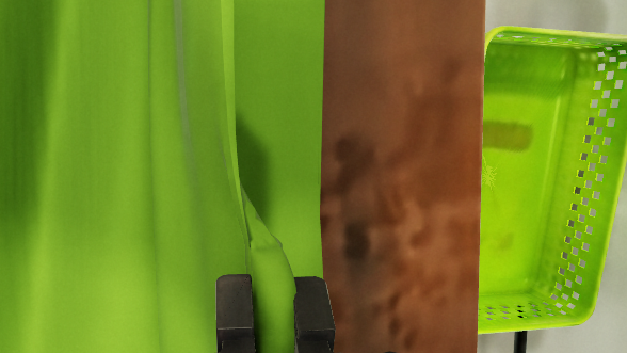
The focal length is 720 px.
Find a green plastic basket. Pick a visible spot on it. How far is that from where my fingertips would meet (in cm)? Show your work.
Where the fingertips would meet: pixel (269, 304), depth ≈ 16.7 cm
Green plastic basket: pixel (528, 169), depth ≈ 70.6 cm
Ahead = object depth - fingertip depth = 70.6 - 16.7 = 53.9 cm
Right of the fingertips ≈ 24.1 cm
Down from the fingertips ≈ -11.5 cm
Total distance = sqrt(ahead^2 + right^2 + down^2) = sqrt(53.9^2 + 24.1^2 + (-11.5)^2) = 60.2 cm
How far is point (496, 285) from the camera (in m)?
0.740
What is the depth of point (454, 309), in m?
0.307
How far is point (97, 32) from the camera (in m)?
0.206
